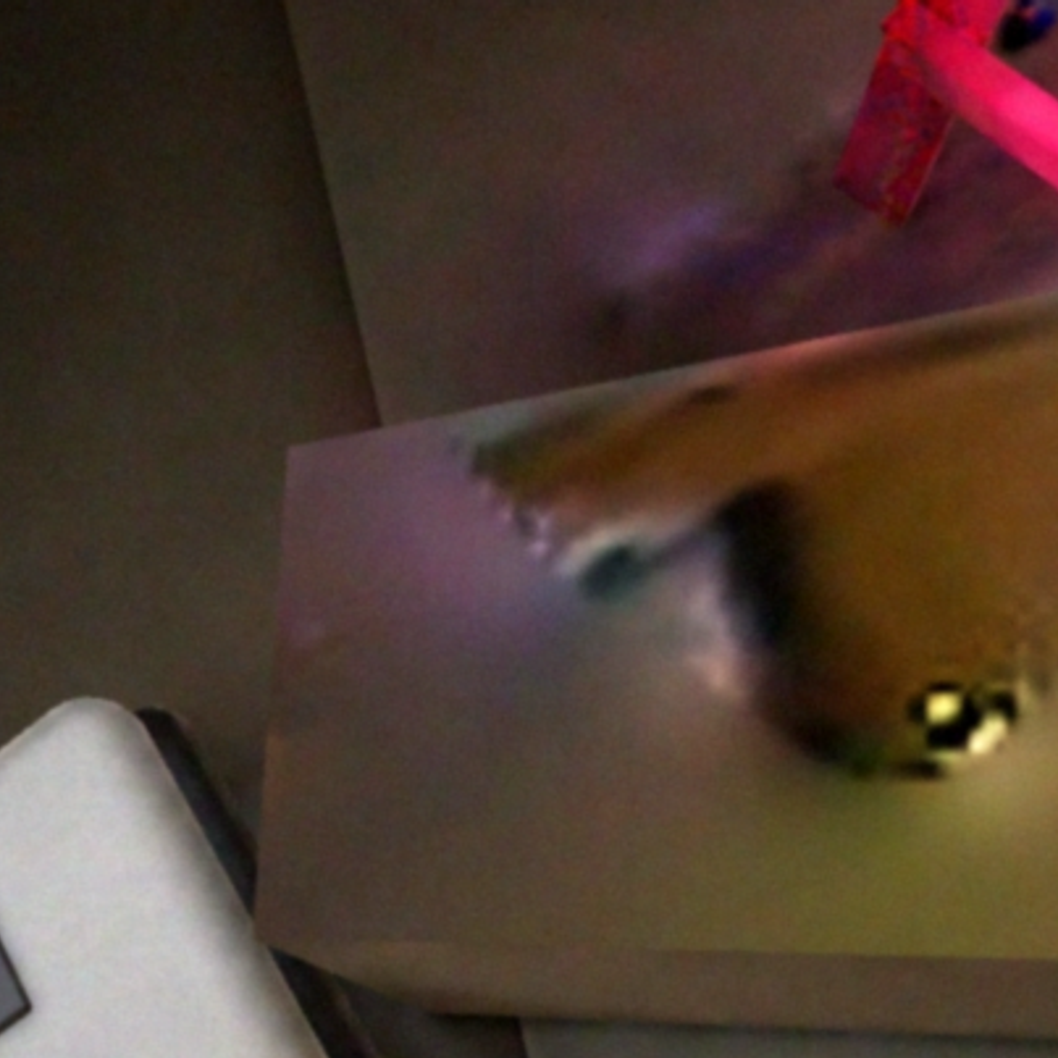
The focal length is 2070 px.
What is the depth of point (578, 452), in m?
1.168
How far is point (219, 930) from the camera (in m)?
1.284
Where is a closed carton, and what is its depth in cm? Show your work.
Location: (486, 765)
Edges: (759, 1026), (788, 347)
Span in pixels = sqrt((788 - 759)^2 + (1026 - 347)^2) = 680 px
Actual span ≈ 39.7 cm
Depth = focal length * actual span / span in pixels = 2070 * 39.7 / 680 = 120.9 cm
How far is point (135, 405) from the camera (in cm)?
166.1
